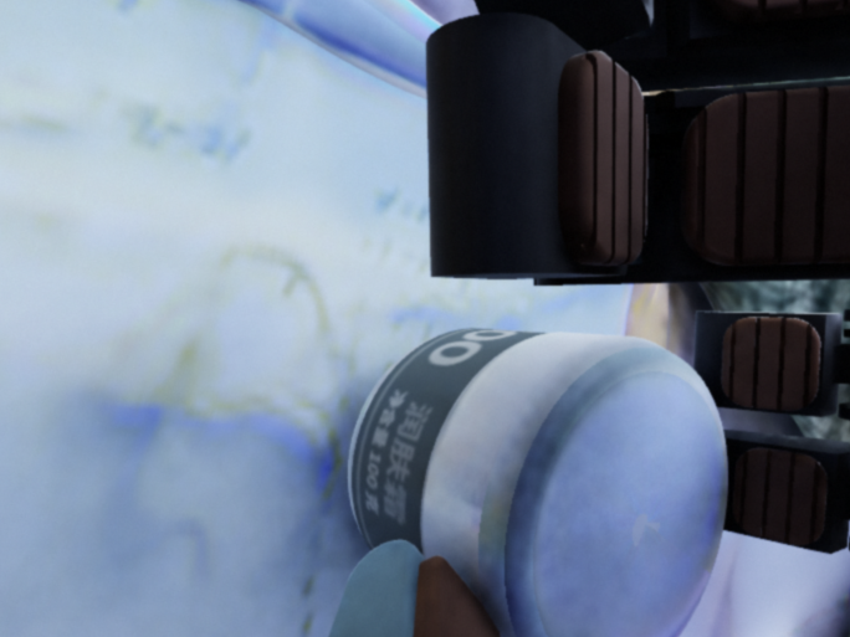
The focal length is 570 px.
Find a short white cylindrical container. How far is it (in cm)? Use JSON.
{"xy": [403, 458], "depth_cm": 10.6}
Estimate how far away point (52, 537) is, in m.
0.105
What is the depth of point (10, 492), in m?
0.101
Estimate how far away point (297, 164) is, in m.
0.129
